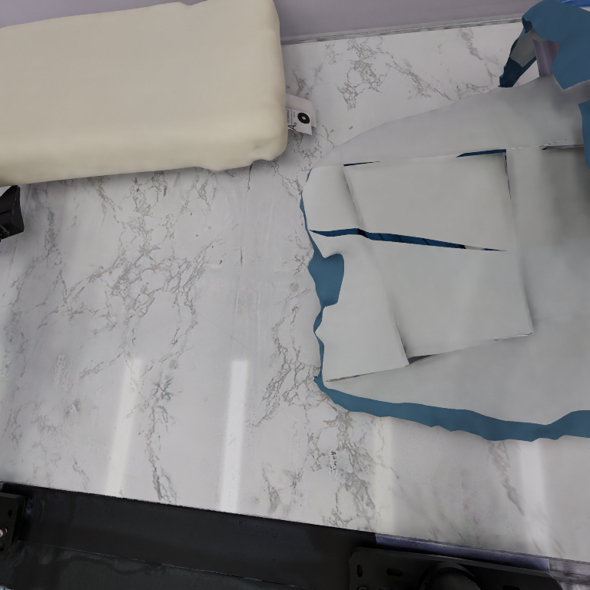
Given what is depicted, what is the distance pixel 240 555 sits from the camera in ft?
1.250

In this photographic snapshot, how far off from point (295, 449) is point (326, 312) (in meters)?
0.187

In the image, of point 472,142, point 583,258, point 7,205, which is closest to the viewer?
point 472,142

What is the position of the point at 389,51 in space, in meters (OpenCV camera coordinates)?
(0.148, -0.385, 0.520)

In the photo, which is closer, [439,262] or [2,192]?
[439,262]

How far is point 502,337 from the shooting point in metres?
0.309

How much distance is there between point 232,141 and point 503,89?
30.6cm

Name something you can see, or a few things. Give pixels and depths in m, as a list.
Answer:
- cream pillow [145, 110]: 0.440 m

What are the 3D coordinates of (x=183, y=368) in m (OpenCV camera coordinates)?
(-0.150, 0.099, 0.447)

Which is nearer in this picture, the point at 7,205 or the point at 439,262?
the point at 439,262

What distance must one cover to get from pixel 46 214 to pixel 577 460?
0.803 m

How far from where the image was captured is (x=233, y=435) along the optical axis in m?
0.416

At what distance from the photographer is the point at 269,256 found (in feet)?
1.532

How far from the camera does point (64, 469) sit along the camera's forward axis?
0.438 metres

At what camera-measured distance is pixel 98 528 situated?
412 millimetres

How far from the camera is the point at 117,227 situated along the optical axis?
51.8 cm

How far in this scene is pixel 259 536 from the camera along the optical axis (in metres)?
0.383

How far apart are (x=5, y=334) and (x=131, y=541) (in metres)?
0.355
